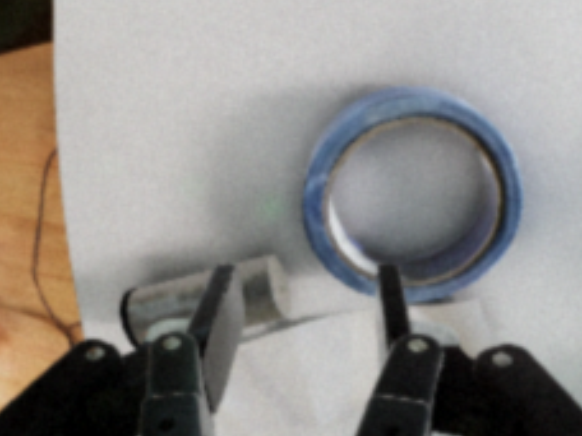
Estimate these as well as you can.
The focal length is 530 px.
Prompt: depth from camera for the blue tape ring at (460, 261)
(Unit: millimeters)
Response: Close to 232 mm.

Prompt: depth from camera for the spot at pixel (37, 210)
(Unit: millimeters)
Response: Close to 1089 mm.

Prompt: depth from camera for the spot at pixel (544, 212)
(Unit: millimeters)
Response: Close to 240 mm.

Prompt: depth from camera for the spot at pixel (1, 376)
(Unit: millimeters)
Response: Close to 1322 mm.

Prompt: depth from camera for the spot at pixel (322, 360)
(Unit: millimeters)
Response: Close to 287 mm.

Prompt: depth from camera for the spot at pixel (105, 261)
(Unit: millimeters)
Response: Close to 278 mm.

